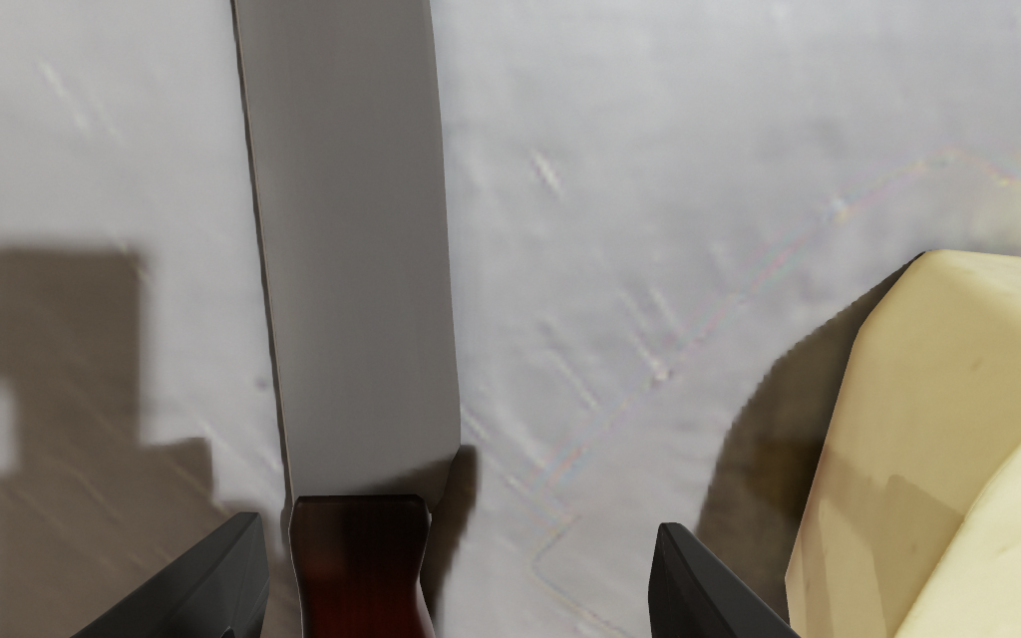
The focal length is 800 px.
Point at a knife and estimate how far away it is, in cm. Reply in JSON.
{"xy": [374, 368], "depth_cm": 16.3}
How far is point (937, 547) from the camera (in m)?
0.128
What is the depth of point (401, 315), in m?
0.159
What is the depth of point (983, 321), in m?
0.134
